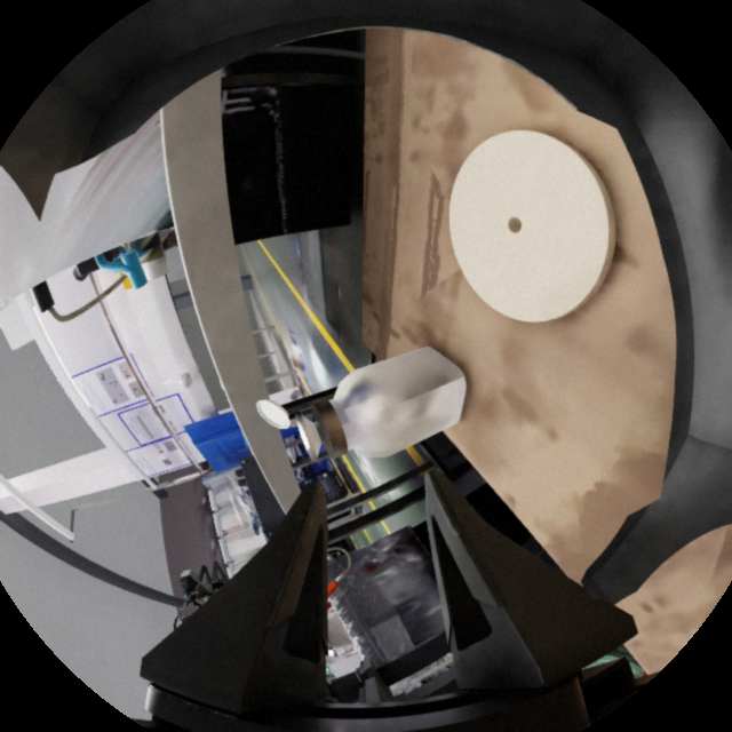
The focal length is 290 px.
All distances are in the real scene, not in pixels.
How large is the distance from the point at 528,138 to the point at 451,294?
12.1 centimetres

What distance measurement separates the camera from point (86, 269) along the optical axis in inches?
8.01

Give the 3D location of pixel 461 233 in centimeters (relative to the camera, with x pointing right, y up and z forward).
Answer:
(5.6, 7.8, 15.4)

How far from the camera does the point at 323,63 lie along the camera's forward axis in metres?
0.691

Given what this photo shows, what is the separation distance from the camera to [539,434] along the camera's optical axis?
15.7 cm

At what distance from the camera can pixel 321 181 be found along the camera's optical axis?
1028mm

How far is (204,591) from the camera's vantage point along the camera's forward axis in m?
0.465

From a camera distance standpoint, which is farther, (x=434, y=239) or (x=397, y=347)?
(x=397, y=347)

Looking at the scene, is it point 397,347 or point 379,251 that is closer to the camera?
point 379,251

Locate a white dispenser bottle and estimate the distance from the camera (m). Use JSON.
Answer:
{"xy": [390, 423], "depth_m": 0.183}

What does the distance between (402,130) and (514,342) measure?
0.180 meters

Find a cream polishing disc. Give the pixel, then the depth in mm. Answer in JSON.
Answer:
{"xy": [534, 251], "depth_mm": 115}

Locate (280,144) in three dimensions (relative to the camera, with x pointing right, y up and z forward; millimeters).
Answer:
(-325, 844, 860)

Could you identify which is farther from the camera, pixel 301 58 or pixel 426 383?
pixel 301 58

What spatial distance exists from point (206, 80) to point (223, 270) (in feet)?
0.453

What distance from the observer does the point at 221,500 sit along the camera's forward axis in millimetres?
943

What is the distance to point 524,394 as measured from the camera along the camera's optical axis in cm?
16.2

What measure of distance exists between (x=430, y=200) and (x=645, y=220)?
0.144 m

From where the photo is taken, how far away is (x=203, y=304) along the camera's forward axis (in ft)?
0.630
